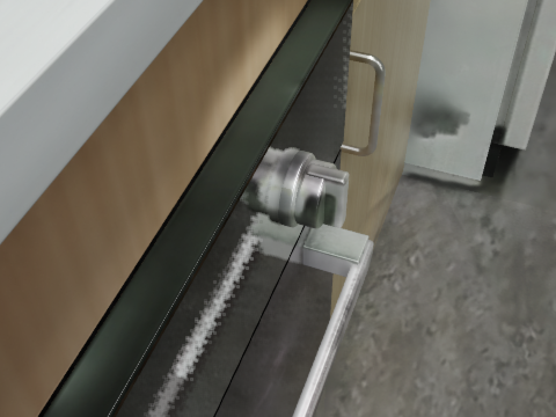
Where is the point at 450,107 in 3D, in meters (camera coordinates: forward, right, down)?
(1.262, 0.303, -0.179)

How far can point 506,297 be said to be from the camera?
3.864 feet

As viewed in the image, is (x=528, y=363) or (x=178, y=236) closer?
(x=178, y=236)

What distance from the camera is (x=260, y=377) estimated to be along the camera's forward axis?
0.474m

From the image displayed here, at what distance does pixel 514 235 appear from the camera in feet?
4.157

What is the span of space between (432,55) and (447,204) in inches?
11.13

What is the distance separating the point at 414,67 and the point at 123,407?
85.0 cm

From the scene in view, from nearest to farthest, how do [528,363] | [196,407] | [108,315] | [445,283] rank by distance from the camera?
[108,315] → [196,407] → [528,363] → [445,283]

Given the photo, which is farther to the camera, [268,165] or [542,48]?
[542,48]

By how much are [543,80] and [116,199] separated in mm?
1041

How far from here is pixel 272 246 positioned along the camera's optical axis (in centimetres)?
41.0

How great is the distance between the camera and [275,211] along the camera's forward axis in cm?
39.5

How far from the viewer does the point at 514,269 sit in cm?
121.6

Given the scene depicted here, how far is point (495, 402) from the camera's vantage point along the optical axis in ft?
3.445

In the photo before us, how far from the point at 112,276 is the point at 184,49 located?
9.7 cm

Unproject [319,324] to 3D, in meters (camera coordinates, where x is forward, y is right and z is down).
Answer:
(0.650, 0.037, 0.106)

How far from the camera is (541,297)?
117.7cm
